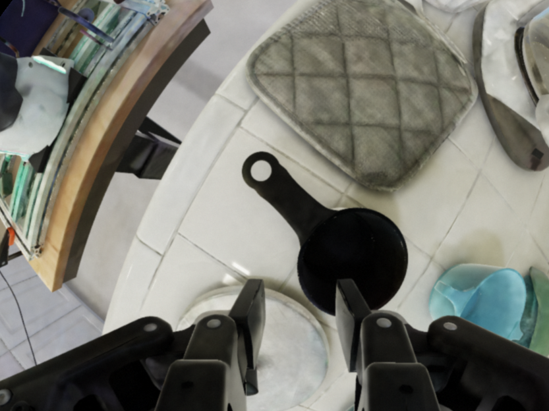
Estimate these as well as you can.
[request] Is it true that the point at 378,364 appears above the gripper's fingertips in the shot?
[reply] No.
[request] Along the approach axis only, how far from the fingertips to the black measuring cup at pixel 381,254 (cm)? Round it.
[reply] 10 centimeters or so.
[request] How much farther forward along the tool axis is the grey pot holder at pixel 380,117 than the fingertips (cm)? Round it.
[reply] That'd be 11 centimeters.
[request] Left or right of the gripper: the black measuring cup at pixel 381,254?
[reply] Looks like right.
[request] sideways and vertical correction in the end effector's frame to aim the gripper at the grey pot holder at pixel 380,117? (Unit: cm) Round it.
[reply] The sideways and vertical offset from the gripper's axis to the grey pot holder at pixel 380,117 is 7 centimeters right and 11 centimeters up.
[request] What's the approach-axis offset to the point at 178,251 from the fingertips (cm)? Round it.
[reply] About 11 centimeters.
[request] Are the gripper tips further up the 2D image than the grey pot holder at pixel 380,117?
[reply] No.
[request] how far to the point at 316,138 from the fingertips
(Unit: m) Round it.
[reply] About 0.14 meters straight-line.
